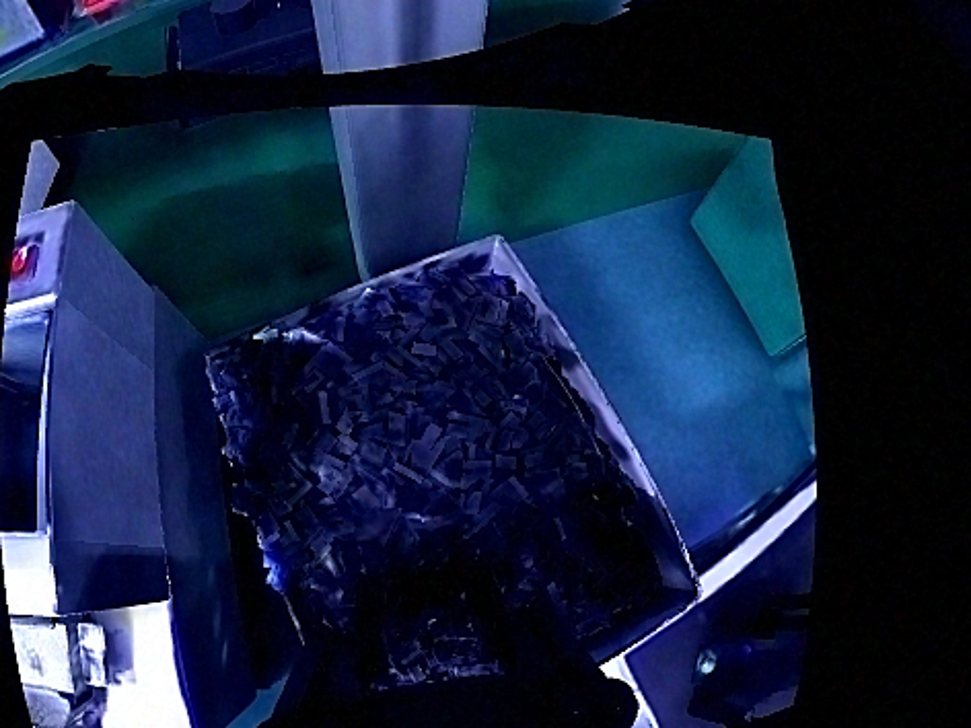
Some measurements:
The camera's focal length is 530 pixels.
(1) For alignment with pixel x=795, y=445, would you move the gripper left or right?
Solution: right
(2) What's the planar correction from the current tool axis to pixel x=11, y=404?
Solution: 16 centimeters left and 5 centimeters up
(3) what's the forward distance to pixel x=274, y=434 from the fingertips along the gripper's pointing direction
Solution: 4 centimeters
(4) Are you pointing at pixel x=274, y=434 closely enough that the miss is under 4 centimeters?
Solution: nope
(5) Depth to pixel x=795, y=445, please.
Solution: 25 centimeters
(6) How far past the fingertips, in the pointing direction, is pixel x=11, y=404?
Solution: 2 centimeters
